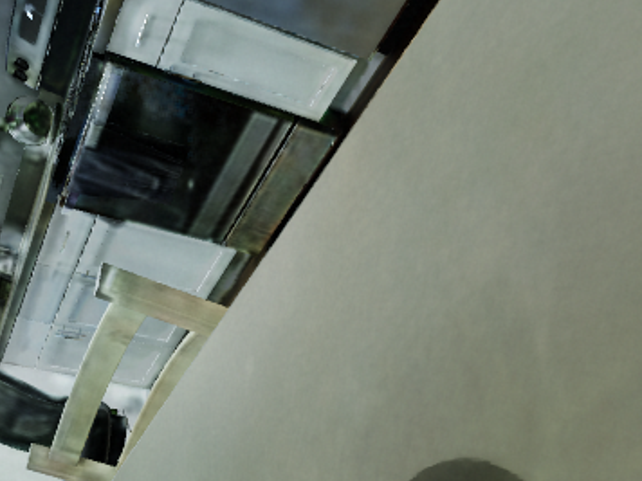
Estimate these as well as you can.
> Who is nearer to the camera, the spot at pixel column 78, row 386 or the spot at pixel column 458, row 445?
the spot at pixel column 458, row 445
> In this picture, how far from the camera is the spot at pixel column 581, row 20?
approx. 29.0 cm
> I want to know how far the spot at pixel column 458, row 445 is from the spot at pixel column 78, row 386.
approx. 90.2 cm
